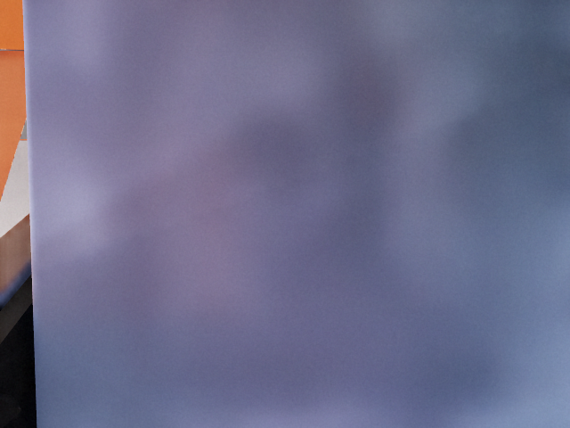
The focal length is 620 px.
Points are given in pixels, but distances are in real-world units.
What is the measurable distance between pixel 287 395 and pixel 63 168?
0.075 ft

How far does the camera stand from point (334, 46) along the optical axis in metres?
0.04

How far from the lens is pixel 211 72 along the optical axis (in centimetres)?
4.4

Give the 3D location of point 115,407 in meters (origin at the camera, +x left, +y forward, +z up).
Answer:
(0.012, 0.044, -0.014)

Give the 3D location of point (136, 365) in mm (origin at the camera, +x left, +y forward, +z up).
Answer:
(11, 44, -11)

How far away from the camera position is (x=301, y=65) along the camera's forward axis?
4.3cm

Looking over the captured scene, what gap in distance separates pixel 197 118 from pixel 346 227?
0.01 m

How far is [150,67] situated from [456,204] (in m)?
0.02

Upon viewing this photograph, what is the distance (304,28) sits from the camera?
0.142 ft

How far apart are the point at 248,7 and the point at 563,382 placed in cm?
3.4

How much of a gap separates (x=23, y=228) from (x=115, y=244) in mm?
19

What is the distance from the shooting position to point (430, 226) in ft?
0.14

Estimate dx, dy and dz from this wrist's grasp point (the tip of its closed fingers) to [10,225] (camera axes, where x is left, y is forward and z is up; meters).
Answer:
(0.214, 0.391, -0.004)

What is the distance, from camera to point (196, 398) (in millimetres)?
44

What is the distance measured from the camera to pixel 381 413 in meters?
0.04

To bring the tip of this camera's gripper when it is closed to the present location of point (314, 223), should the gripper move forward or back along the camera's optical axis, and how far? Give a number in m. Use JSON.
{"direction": "back", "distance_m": 0.038}

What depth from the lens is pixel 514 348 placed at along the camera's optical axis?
0.04m

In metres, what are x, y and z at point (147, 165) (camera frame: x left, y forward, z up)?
(0.010, 0.044, 0.003)

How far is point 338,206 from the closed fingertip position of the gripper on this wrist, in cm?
3.8

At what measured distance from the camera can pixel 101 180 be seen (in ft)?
0.14

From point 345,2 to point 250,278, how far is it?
0.067 feet
